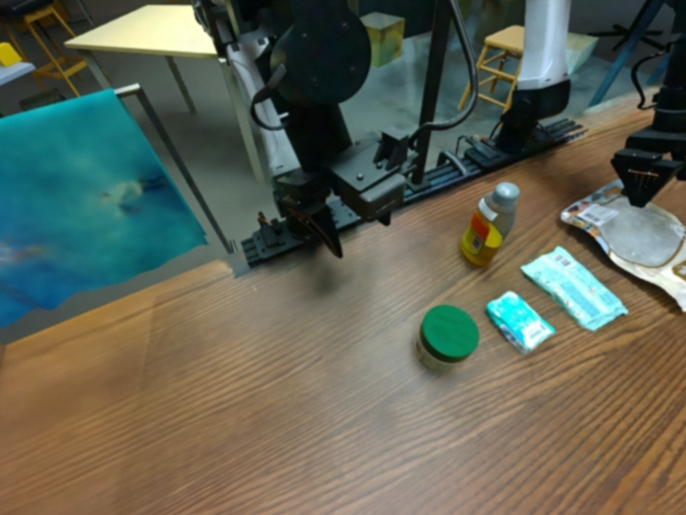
the light green packet near (594, 303) camera depth	45 cm
the bottle near (491, 226) camera depth	44 cm
width of the light green packet near (594, 303) in scene	7 cm
the light green packet near (594, 303) ↔ the bottle near (491, 226) distance	19 cm
